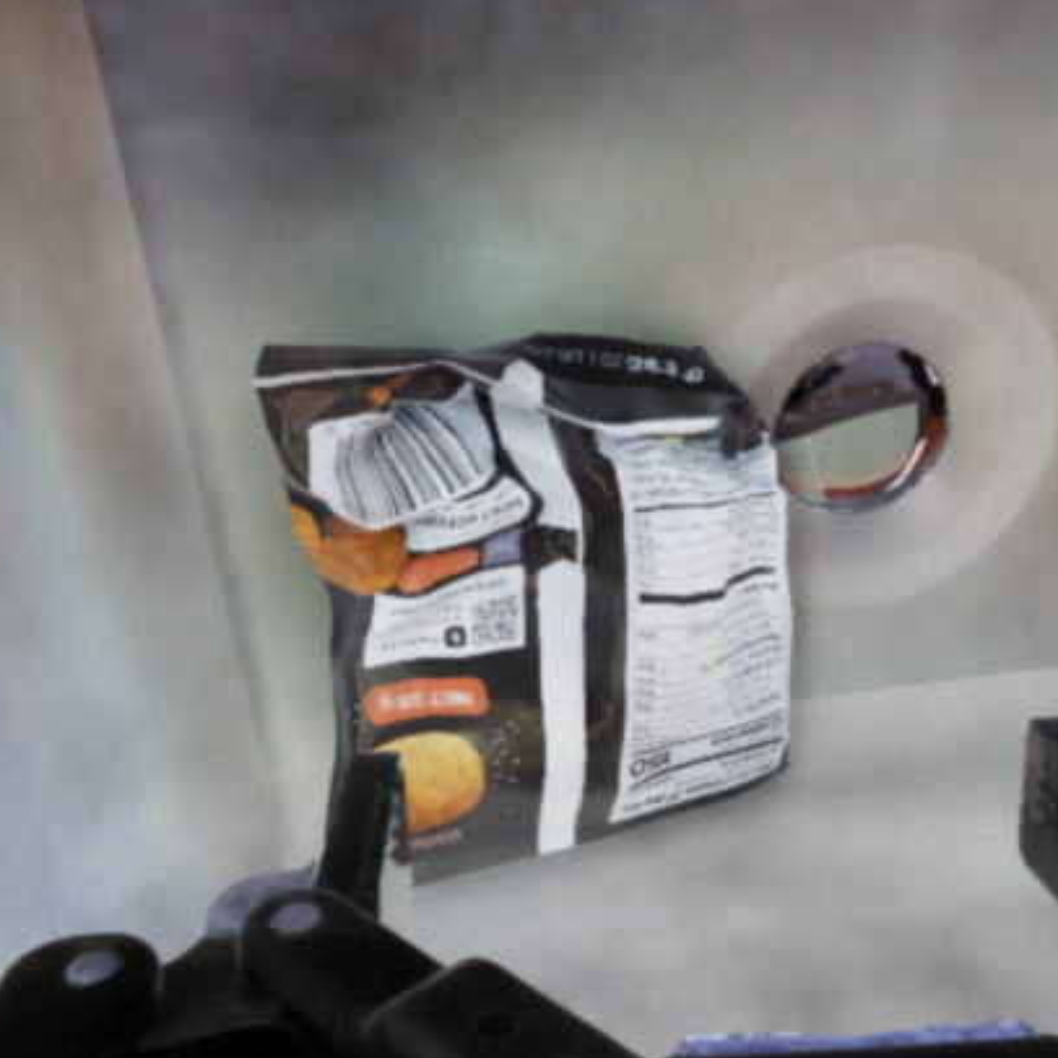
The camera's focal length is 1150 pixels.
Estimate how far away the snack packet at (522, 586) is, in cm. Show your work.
Real size ≈ 10.1 cm
Edge pixels: (332, 617), (784, 544)
Size in the image = sqrt((784 - 332)^2 + (617 - 544)^2) = 458 px
Distance = focal length * real size / size in the image = 1150 * 10.1 / 458 = 25.4 cm
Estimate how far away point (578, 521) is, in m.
0.243
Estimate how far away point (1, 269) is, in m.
0.228
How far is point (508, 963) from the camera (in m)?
0.286
